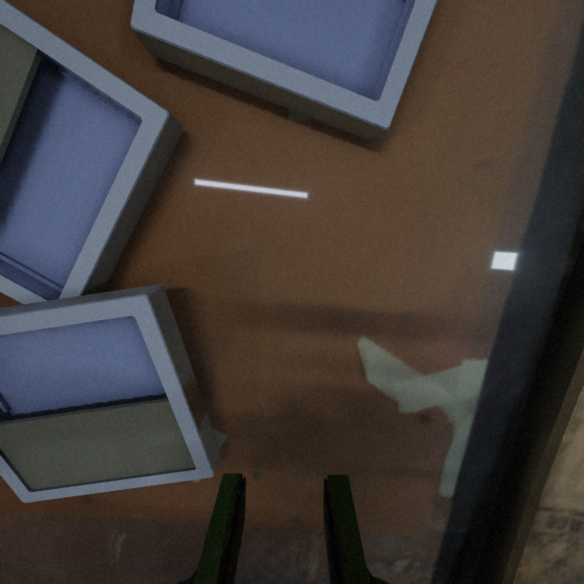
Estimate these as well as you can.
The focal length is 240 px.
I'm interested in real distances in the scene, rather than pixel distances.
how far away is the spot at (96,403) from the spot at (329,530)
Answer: ~0.147 m
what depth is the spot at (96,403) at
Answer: ~0.145 m
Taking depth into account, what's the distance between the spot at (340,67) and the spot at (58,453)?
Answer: ~0.258 m
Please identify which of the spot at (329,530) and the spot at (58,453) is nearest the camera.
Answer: The spot at (329,530)
